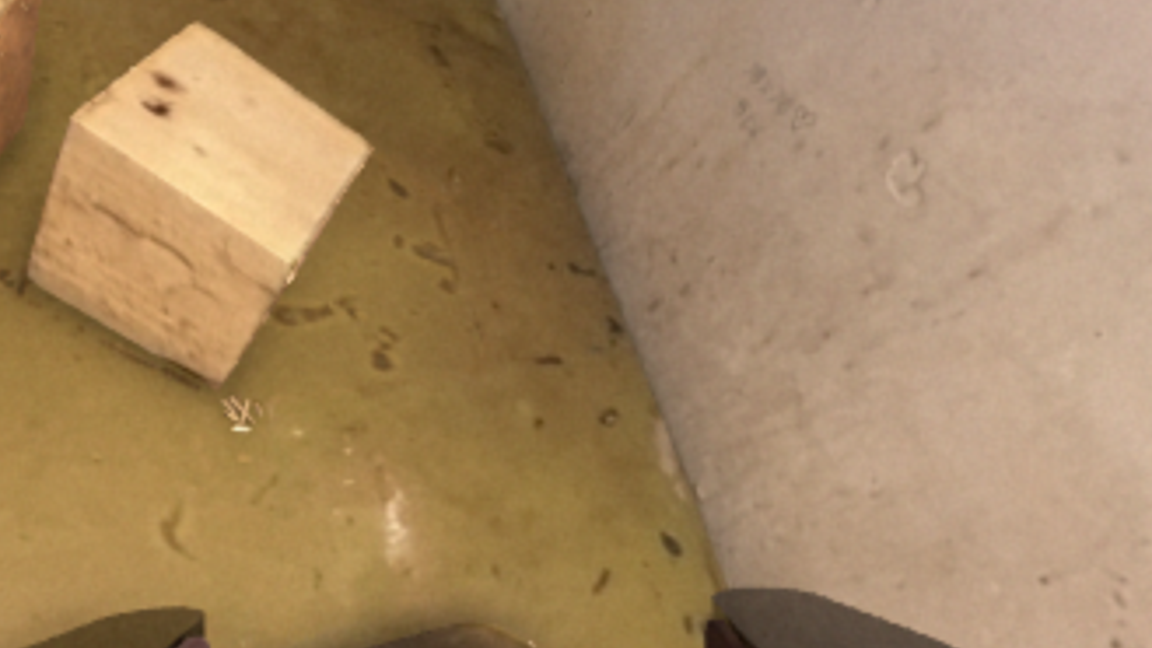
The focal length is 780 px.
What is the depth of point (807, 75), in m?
0.366
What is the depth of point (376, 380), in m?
0.337
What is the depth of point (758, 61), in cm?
38.9
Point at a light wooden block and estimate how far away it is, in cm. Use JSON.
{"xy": [197, 232], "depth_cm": 24.5}
